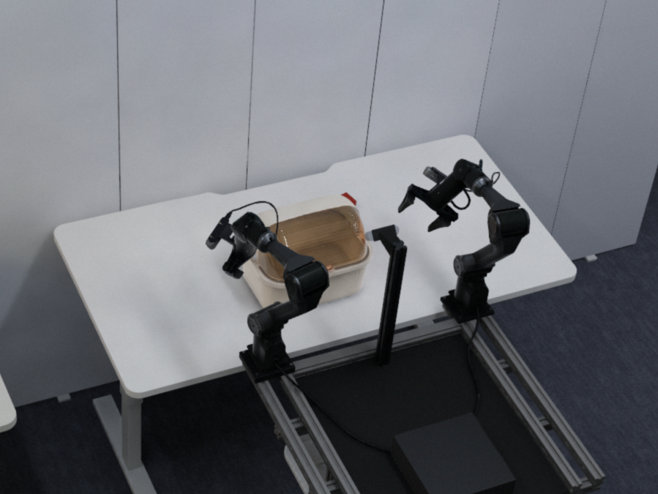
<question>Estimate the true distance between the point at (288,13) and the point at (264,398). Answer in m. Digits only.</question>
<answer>1.12</answer>
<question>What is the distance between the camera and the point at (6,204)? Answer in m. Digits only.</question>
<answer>4.52</answer>
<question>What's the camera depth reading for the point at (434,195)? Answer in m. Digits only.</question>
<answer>4.35</answer>
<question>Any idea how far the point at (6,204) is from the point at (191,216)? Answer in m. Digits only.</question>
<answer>0.55</answer>
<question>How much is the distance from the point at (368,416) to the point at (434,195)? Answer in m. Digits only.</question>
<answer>0.64</answer>
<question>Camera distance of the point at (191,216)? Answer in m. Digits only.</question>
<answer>4.73</answer>
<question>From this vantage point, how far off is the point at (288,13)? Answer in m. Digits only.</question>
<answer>4.51</answer>
